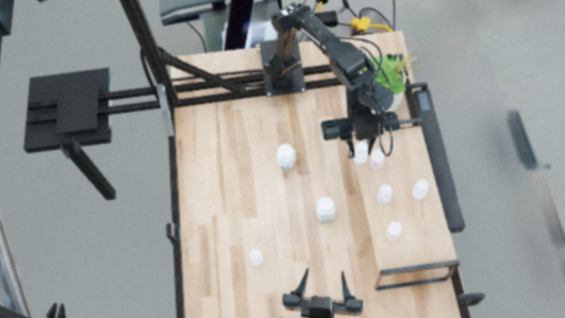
The range from the camera to the point at (221, 170) is 178 cm.
The image puts the point at (196, 239) at a depth of 169 cm.
Measured from the camera, the point at (268, 76) sits behind the point at (322, 288) by 28 cm.
